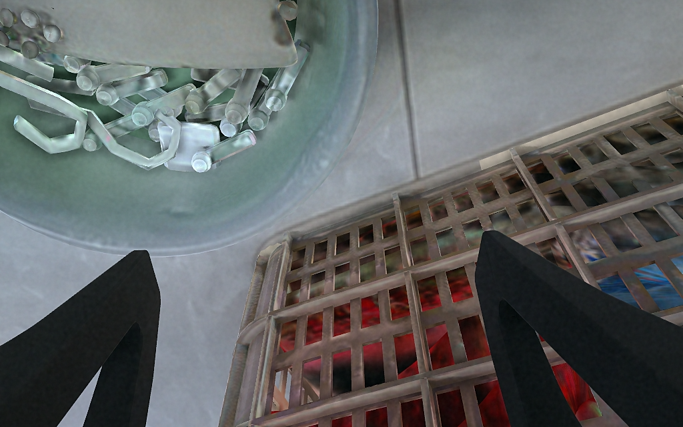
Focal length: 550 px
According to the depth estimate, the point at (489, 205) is 386 millimetres from the camera.
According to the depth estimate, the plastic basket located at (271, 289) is 414 millimetres from the camera.
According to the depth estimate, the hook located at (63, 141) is 373 millimetres from the camera.
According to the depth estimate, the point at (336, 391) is 435 millimetres from the camera.
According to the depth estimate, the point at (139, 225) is 373 millimetres from the camera.
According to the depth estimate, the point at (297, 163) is 342 millimetres from the camera.
